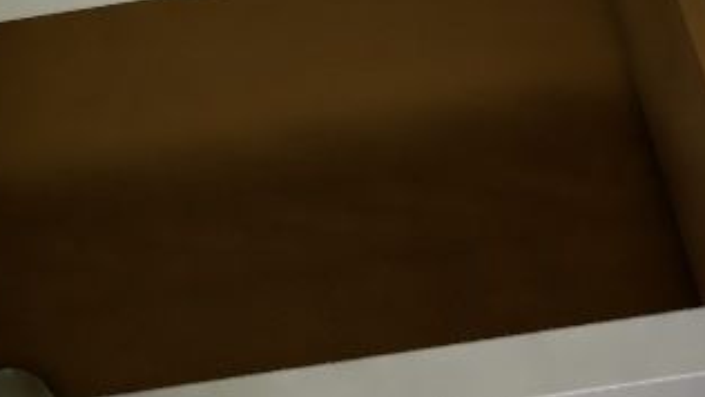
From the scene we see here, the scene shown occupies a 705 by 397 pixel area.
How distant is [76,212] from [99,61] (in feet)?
0.289

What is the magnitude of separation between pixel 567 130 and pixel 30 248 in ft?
0.799

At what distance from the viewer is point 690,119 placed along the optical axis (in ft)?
1.144

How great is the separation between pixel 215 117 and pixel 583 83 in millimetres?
173

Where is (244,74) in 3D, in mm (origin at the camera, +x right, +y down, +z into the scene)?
(-52, -60, 471)

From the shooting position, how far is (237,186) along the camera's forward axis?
43.7 cm

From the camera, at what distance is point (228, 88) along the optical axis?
46.8 centimetres

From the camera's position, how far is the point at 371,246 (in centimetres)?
40.9

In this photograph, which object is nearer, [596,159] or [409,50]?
[596,159]

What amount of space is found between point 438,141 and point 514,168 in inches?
1.46

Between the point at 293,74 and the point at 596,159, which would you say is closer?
the point at 596,159

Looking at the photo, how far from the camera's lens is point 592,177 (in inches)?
16.14

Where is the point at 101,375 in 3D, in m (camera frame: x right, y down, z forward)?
(-0.101, 0.072, 0.398)

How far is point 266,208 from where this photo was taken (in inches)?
16.85

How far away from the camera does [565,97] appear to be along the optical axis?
1.425ft

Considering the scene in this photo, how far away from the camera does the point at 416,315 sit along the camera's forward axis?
38.9 cm
